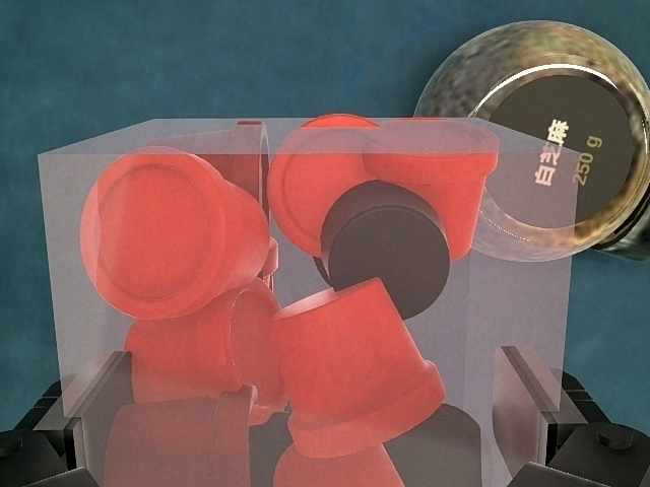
range to the spot at pixel column 649, row 19 ... 319 millimeters
the spot at pixel column 25, row 295 z-depth ... 346 millimeters
the spot at pixel column 308, row 64 camera range ... 322 millimeters
